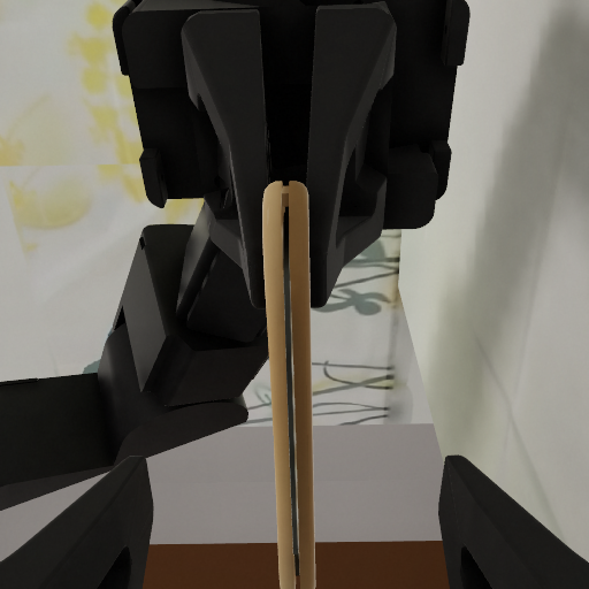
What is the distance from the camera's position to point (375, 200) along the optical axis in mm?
173

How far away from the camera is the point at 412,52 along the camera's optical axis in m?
0.183

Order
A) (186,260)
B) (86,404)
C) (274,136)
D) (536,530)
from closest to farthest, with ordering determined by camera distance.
(536,530) → (274,136) → (186,260) → (86,404)

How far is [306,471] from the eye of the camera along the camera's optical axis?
0.431 feet

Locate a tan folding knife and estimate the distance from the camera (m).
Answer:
(298, 467), 0.131 m

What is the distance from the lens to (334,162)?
0.125m

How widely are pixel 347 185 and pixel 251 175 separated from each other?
0.173 feet

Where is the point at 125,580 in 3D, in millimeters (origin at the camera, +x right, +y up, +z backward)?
(-26, -45, -94)

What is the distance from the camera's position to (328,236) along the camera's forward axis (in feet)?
0.381

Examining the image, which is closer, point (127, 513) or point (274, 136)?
point (127, 513)

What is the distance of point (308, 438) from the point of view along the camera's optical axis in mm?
129

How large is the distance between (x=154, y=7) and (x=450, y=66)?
89mm

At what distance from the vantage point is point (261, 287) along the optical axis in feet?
0.388

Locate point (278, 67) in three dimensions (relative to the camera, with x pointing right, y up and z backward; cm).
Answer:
(-0.4, 6.2, -16.5)

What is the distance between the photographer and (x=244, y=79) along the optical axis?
5.47 inches

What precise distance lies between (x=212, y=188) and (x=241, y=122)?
52mm

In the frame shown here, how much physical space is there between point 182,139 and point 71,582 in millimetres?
155

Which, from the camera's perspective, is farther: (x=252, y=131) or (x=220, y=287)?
(x=220, y=287)
